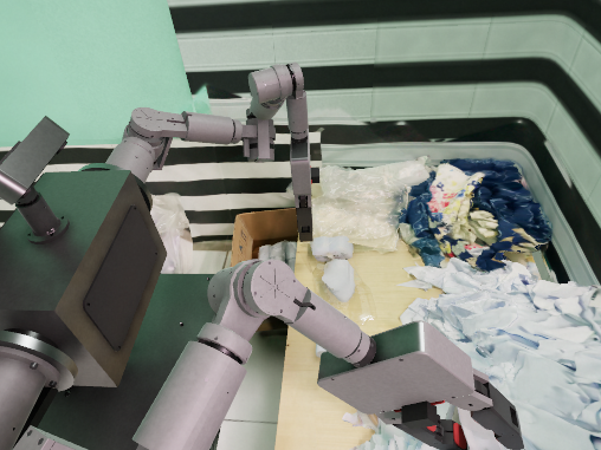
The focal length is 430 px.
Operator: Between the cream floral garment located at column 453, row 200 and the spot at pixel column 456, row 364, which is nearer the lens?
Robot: spot at pixel column 456, row 364
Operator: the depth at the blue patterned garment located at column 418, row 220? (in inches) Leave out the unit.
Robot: 51.8
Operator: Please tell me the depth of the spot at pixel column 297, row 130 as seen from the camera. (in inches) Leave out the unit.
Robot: 40.2
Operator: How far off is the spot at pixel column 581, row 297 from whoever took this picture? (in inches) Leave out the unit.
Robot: 37.7
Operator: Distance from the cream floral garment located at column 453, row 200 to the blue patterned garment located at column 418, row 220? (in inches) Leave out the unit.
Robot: 5.1
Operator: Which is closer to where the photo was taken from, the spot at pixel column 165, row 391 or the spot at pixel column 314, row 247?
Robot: spot at pixel column 165, row 391
